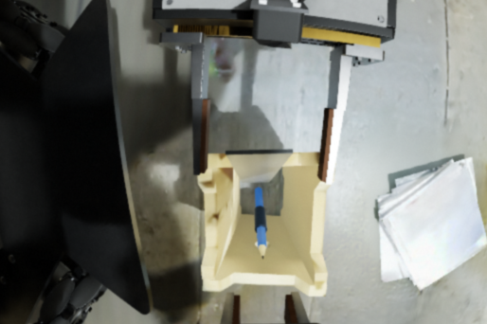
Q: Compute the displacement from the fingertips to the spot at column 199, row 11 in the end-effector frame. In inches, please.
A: 1.4 left, 6.0 up, 1.7 forward
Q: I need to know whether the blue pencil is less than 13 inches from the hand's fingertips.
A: Yes
